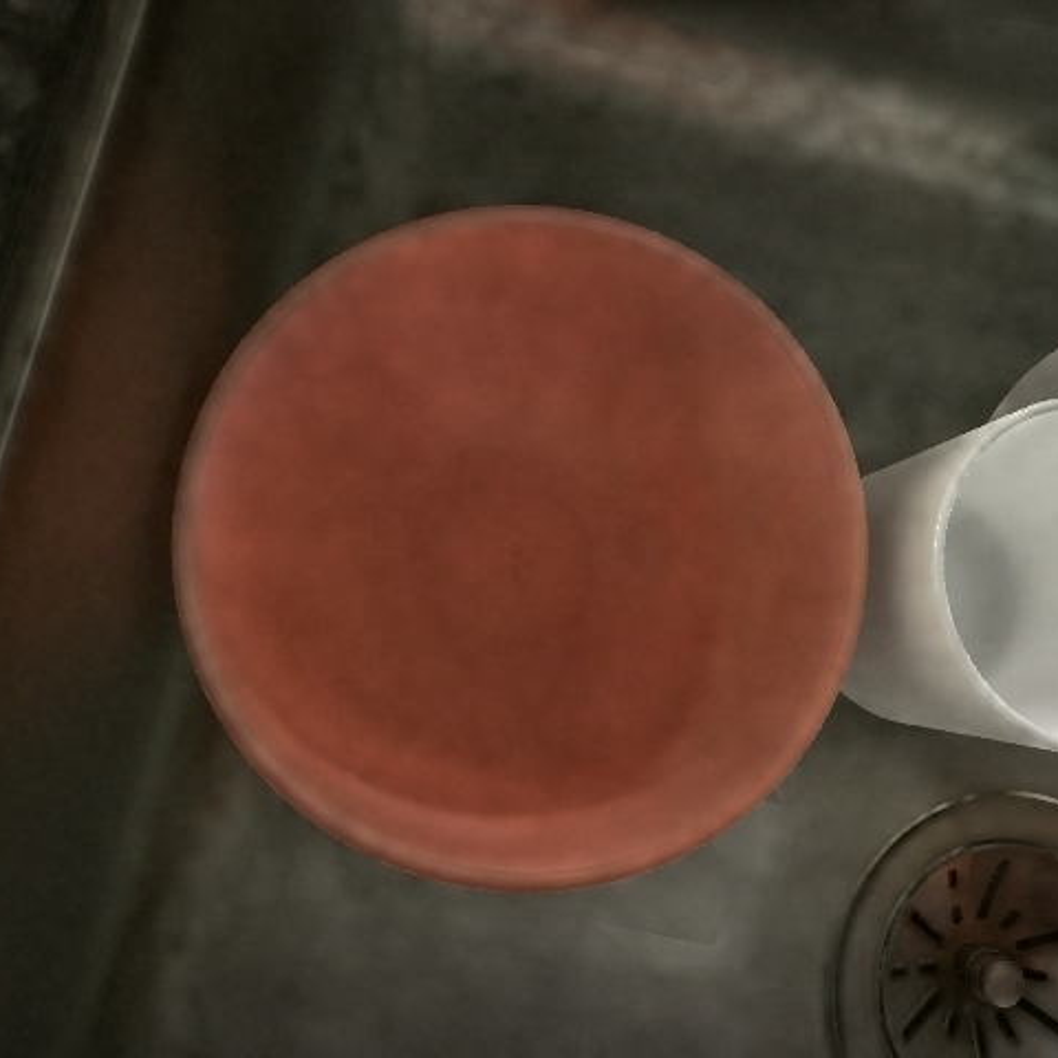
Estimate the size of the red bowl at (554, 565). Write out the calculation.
Physical size ≈ 15.1 cm
Opposite edges: (172, 548), (868, 548)
Size in the image = 868 - 172 = 696 px
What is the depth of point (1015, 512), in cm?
27.1
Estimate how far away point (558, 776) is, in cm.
23.9
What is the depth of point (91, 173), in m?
0.138
